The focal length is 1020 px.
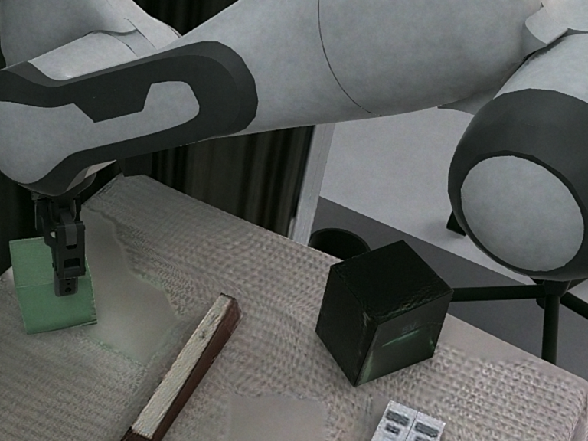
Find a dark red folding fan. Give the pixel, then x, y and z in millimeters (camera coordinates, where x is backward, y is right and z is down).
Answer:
[167,400], at (-974, -121, 171)

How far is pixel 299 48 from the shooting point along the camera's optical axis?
2.005 feet

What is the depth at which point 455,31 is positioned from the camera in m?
0.549

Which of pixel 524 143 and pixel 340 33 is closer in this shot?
pixel 524 143

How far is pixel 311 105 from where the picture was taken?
63.1 centimetres

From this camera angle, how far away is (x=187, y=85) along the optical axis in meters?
0.636

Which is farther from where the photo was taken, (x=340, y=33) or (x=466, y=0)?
(x=340, y=33)

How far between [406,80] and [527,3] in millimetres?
78

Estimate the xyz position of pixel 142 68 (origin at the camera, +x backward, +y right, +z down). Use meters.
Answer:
(-0.650, -0.096, -0.096)

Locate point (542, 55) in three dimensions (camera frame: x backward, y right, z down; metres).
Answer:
(-0.553, 0.134, -0.089)

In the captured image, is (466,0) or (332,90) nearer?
(466,0)

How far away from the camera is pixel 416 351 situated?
42.07 inches

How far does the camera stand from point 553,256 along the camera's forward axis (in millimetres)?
511

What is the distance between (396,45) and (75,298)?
0.554 meters

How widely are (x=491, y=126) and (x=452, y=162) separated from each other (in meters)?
0.033

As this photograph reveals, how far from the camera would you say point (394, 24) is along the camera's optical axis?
0.566 meters

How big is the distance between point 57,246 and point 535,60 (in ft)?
1.704

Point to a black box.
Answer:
(364, 301)

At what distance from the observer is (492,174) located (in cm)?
50.7
